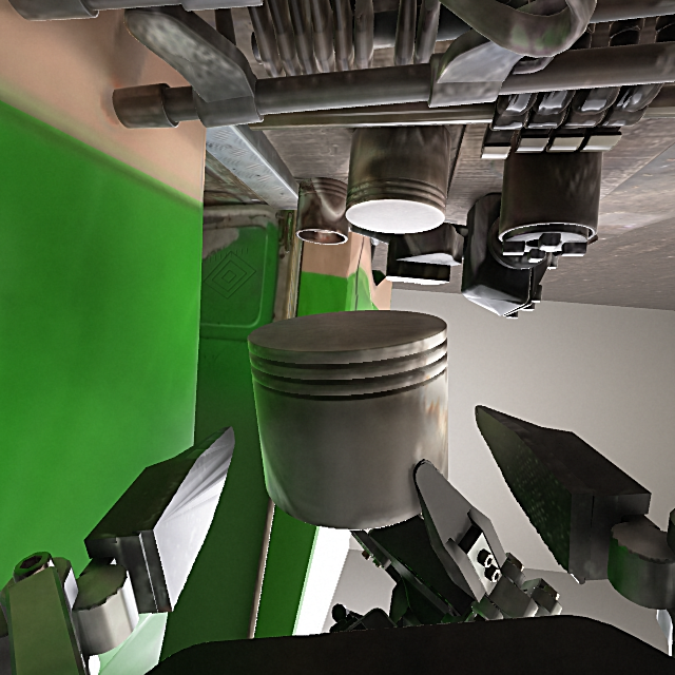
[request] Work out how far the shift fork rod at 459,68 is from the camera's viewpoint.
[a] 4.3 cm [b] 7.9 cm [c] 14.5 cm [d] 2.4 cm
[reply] c
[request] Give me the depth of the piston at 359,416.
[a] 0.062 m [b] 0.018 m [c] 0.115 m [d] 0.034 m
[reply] c
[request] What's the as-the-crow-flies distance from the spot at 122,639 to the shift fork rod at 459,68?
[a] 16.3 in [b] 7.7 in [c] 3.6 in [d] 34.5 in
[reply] b
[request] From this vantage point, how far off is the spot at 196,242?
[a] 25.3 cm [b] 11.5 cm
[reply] a
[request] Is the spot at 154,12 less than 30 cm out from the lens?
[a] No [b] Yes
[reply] b
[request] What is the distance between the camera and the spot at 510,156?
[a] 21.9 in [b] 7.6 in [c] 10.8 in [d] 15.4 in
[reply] c
